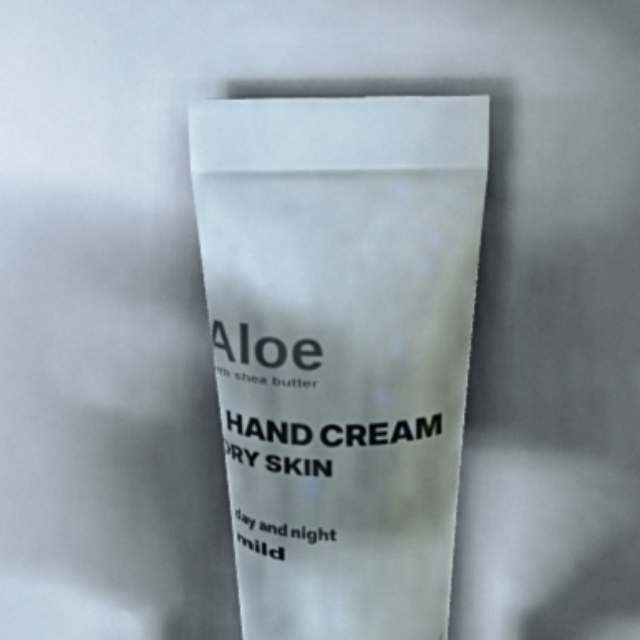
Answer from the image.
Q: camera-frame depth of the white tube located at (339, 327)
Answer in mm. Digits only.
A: 129
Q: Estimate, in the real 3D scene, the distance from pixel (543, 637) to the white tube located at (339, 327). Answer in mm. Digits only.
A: 58
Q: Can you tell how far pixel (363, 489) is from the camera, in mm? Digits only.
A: 132
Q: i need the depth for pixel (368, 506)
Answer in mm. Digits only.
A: 133
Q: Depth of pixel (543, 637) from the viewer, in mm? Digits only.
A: 159
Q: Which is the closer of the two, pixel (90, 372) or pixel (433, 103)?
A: pixel (433, 103)
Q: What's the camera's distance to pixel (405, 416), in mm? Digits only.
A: 132
